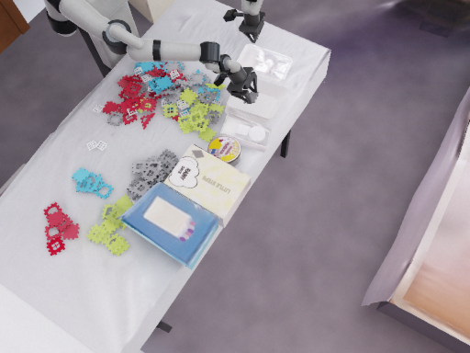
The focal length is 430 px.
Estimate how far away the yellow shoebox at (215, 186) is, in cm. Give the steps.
Actual size ≈ 23.7 cm
Opposite edges: (179, 160), (239, 204)
Size in pixels = √((239 - 179)² + (204 - 160)²) = 74 px
Distance from the camera = focal length × actual size / size in pixels = 430 × 23.7 / 74 = 137.7 cm
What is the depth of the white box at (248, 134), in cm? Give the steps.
Actual size ≈ 17.4 cm
Opposite edges: (223, 124), (268, 142)
Size in pixels = √((268 - 223)² + (142 - 124)²) = 48 px
Distance from the camera = focal length × actual size / size in pixels = 430 × 17.4 / 48 = 155.9 cm
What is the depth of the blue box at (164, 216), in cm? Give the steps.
Actual size ≈ 25.2 cm
Opposite edges: (139, 199), (207, 245)
Size in pixels = √((207 - 139)² + (245 - 199)²) = 82 px
Distance from the camera = focal length × actual size / size in pixels = 430 × 25.2 / 82 = 132.1 cm
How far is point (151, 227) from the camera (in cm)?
128.8
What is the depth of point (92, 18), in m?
1.29
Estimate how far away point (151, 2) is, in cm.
253.7
